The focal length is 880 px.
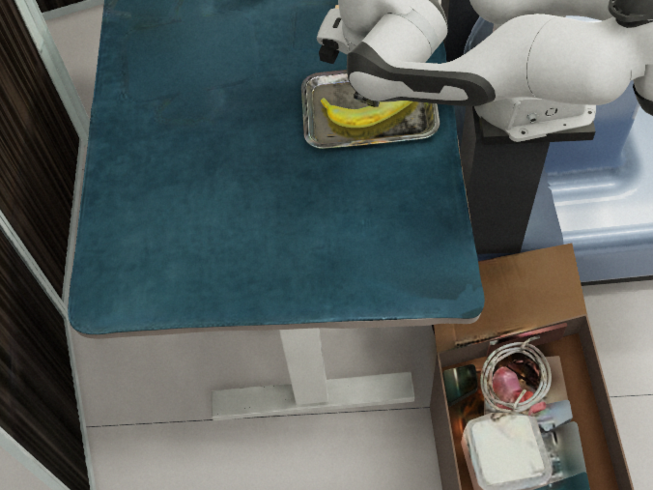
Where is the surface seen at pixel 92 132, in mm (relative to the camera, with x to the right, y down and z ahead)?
(-463, -222, 1728)

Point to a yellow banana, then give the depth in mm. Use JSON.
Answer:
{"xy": [342, 118], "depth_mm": 1674}

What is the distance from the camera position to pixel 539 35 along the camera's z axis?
3.811 feet

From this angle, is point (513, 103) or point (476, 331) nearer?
point (513, 103)

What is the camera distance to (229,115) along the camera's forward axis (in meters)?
1.73

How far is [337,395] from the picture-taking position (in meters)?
2.16

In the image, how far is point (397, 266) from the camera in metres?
1.54

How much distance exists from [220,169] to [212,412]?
744mm

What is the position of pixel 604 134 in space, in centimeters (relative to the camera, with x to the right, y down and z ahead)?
(62.3, -24.7, 200.4)

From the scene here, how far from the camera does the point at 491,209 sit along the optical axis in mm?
1882

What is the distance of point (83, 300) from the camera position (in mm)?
1536

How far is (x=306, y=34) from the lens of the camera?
183.0 centimetres

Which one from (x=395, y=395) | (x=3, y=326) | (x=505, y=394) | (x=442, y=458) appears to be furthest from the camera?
(x=395, y=395)

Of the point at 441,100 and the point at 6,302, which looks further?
the point at 6,302

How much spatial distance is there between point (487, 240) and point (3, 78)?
46.20 inches

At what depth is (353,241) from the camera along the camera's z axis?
5.148ft

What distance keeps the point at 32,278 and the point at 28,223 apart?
0.465 feet

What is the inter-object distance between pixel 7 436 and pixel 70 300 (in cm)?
25.2
